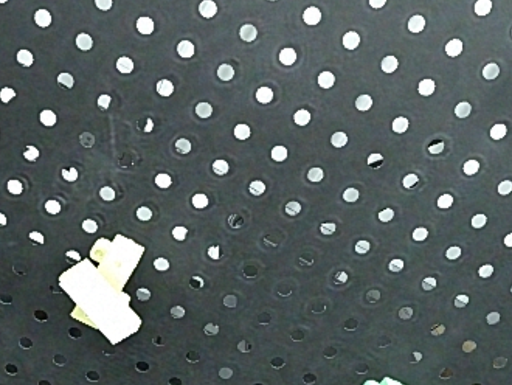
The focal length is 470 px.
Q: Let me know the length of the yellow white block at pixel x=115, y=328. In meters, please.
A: 0.033
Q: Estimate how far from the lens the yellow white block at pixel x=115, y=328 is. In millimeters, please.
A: 174
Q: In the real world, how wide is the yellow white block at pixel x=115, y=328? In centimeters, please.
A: 1.3
